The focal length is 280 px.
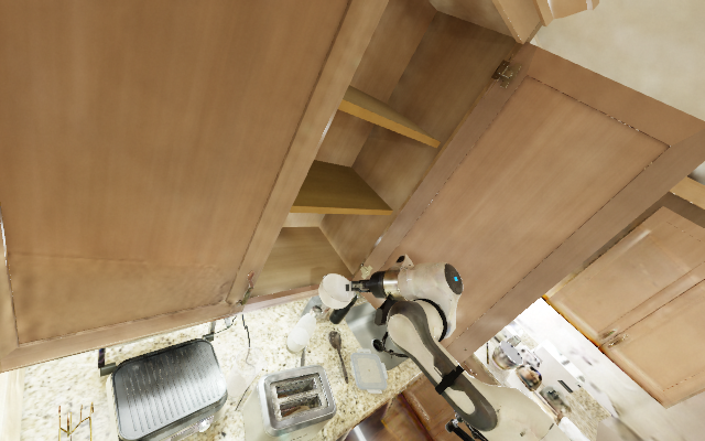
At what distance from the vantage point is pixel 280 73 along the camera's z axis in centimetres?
38.7

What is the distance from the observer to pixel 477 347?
0.810m

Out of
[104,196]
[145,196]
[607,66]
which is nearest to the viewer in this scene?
[104,196]

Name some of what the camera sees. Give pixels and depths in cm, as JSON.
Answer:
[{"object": "plastic container lid", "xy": [364, 379], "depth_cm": 130.9}, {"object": "white bowl", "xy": [333, 291], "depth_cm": 87.1}, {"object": "silver toaster", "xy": [260, 417], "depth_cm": 85.0}, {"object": "kitchen appliance", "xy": [194, 386], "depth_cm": 90.2}]

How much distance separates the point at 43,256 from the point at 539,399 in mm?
2382

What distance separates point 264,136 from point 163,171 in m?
0.149

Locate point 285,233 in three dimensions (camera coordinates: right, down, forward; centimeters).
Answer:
(-25.4, 4.8, 106.2)

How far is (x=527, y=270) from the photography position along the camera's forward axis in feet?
2.355

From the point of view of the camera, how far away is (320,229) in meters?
1.194

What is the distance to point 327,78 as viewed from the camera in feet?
1.395

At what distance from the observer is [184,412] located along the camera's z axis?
839 mm

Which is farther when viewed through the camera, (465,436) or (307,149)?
(465,436)

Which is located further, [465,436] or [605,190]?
[465,436]

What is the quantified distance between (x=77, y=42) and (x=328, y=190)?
0.586 m

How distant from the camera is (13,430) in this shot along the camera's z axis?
68.0 centimetres

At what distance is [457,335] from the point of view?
841 mm

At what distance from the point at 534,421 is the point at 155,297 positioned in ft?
2.329

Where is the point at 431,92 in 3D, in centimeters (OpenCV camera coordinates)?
(23.7, -38.5, 83.8)
